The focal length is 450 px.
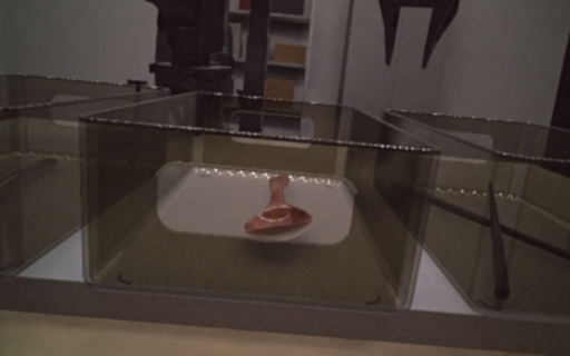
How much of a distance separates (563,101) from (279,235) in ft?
5.18

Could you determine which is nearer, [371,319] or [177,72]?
[371,319]

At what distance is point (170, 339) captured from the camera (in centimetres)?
20.1

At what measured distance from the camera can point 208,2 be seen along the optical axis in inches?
23.28

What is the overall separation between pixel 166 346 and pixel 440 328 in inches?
5.02

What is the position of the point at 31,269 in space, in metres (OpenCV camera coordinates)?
(-0.121, 0.044, 0.214)

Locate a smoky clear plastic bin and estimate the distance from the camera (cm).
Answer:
(145,162), 18.0 cm

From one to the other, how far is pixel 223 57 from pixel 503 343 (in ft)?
1.96

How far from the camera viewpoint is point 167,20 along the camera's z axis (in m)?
0.62

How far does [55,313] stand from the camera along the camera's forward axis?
0.693 feet

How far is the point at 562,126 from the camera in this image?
4.854 feet

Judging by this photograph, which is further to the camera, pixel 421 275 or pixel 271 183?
pixel 271 183

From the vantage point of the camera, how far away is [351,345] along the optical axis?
0.21 metres

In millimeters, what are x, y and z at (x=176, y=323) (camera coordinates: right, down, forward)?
(-52, 69, 212)

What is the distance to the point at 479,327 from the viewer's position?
213mm

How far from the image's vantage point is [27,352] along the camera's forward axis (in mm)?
184

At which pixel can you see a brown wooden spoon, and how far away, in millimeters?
(274, 215), 294 millimeters

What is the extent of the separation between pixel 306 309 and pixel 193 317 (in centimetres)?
5.4

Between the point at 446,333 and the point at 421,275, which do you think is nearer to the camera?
the point at 446,333
